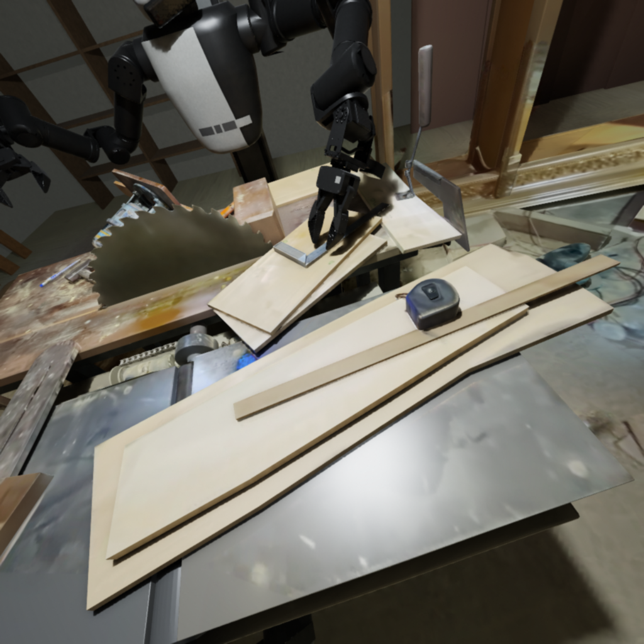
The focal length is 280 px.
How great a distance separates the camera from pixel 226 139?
98.4 cm

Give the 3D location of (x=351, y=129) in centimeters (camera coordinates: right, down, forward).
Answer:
(6.0, -38.8, 56.9)

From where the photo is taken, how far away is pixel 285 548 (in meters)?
0.38

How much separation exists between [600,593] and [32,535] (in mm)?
1452

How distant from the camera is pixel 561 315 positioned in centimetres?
48.5

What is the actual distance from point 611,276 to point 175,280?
214.0cm

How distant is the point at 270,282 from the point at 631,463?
1432 millimetres

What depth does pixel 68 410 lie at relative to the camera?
60.3cm

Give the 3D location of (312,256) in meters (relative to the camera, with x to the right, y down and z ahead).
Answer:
(-0.024, -0.162, 0.693)

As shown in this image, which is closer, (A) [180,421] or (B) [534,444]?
(B) [534,444]

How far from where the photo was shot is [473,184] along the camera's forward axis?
6.240 ft

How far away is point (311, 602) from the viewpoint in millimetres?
388

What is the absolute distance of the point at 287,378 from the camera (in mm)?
494

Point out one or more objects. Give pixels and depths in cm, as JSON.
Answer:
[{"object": "circular saw blade", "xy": [226, 243], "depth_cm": 74.9}, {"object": "long board", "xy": [188, 443], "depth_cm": 45.5}, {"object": "steel square", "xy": [278, 247], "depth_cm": 73.7}, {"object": "light plywood board", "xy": [371, 243], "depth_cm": 71.2}, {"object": "thin wooden lath", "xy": [326, 376], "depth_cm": 47.2}]

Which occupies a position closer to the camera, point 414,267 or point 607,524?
point 607,524

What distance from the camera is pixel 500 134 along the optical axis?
1.85 metres

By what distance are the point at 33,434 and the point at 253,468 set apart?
493mm

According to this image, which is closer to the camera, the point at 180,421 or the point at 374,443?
the point at 374,443
